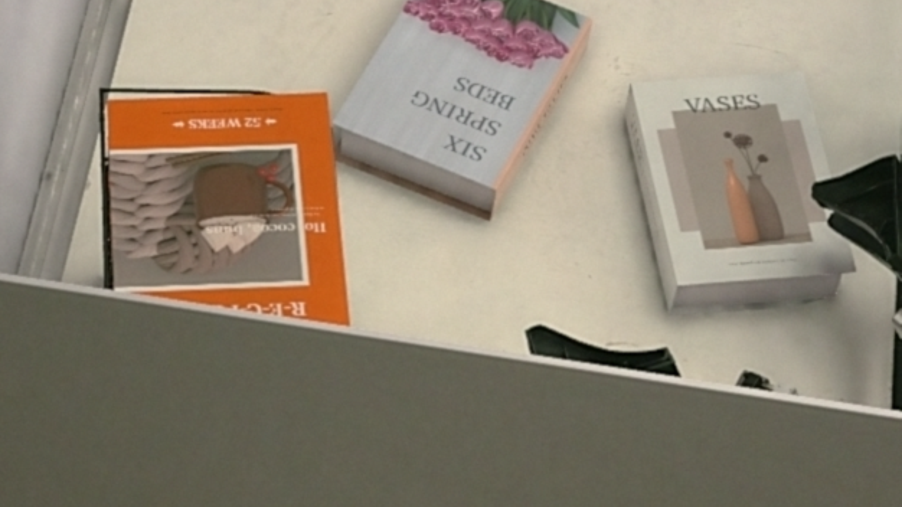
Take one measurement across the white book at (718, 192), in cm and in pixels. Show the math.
Actual size: about 16.2 cm
Edge pixels: (645, 209), (828, 169)
Size in the image = sqrt((828 - 645)^2 + (209 - 169)^2) = 187 px
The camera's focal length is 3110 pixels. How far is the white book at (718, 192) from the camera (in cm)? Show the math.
Distance = focal length * actual size / size in the image = 3110 * 16.2 / 187 = 269.4 cm
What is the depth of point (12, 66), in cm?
251.5
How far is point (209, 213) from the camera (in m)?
2.369
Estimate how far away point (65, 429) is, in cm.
158.1
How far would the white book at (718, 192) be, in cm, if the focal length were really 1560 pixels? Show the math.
Distance = focal length * actual size / size in the image = 1560 * 16.2 / 187 = 135.1 cm
